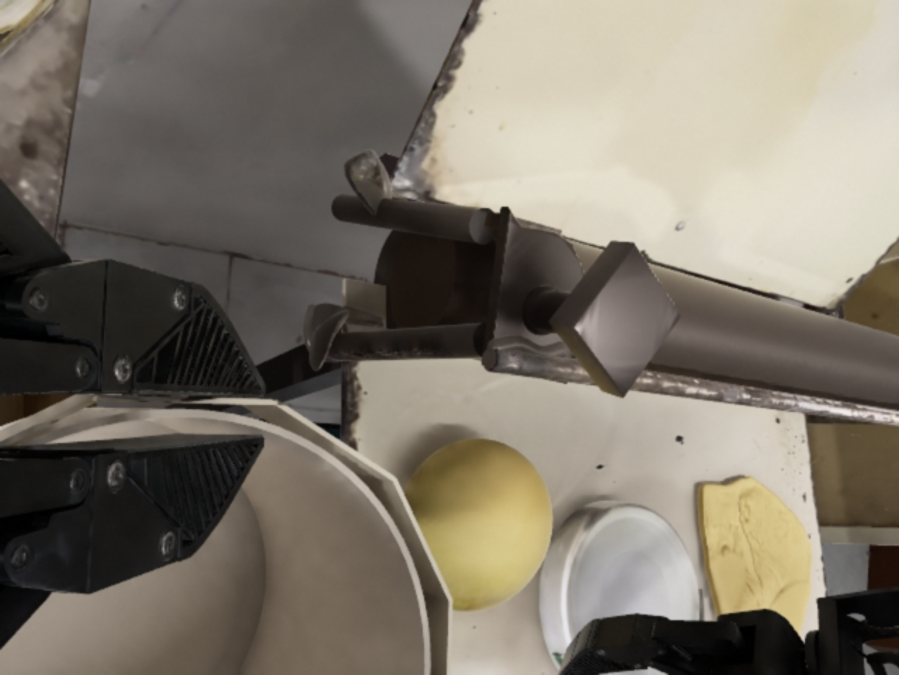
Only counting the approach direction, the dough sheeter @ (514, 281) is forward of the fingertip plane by 7.3 inches.
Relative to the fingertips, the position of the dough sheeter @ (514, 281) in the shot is higher.
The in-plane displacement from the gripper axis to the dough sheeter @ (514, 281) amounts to 2.8 inches right and 2.6 inches up.
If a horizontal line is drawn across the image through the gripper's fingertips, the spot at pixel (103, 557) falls below it.
